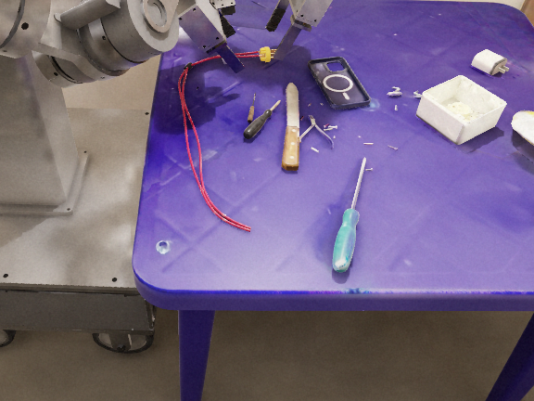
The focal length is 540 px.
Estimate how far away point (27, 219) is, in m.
1.09
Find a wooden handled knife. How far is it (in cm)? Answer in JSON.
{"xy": [294, 127], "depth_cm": 93.7}
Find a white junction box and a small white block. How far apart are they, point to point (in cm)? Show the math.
White junction box: at (465, 90), depth ~ 97.3 cm
Small white block: at (495, 61), depth ~ 105.1 cm
Offset across the image ~ 11.8 cm
Depth offset = 105.1 - 97.3 = 7.8 cm
Distance = sqrt(offset across the image**2 + depth offset**2) = sqrt(11.8**2 + 7.8**2) = 14.1 cm
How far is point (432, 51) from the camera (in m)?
1.12
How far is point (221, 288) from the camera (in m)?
0.73
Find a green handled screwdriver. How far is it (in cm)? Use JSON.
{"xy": [342, 248], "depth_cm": 74.3}
